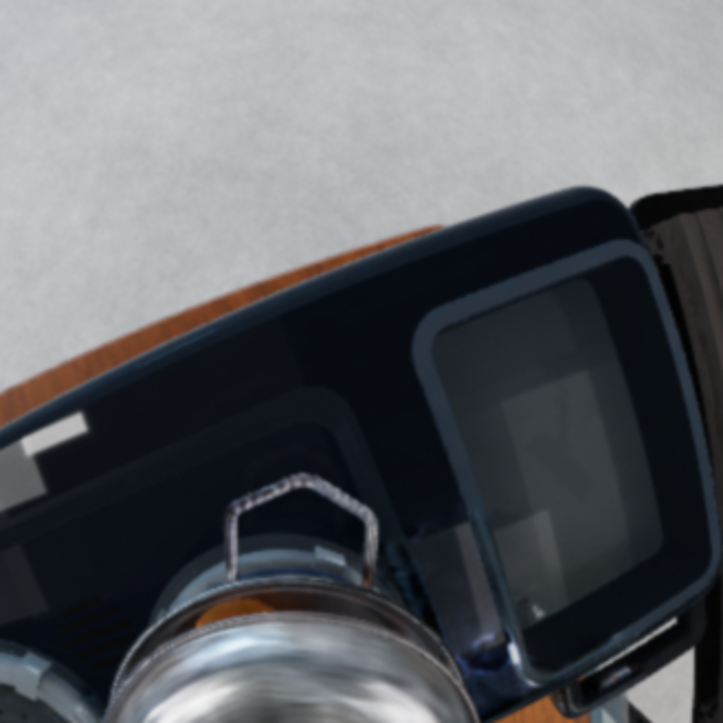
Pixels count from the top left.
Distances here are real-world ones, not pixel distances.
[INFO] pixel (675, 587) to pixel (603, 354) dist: 0.100 m
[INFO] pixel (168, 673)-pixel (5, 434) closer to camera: pixel (168, 673)
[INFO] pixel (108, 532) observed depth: 0.149 m
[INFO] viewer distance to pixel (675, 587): 0.178 m
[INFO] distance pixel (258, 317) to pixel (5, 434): 0.092 m
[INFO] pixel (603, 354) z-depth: 0.210 m
